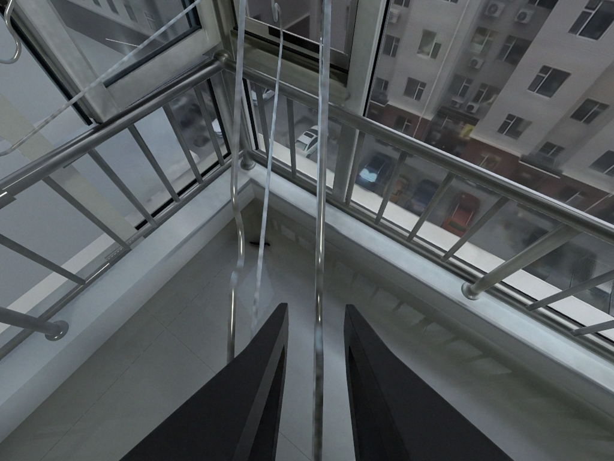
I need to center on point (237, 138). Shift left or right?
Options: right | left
left
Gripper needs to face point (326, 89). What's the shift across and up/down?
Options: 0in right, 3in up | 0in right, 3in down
0in right, 3in up
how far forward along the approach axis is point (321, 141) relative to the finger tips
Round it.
1in.
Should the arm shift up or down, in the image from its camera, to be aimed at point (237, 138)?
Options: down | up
up
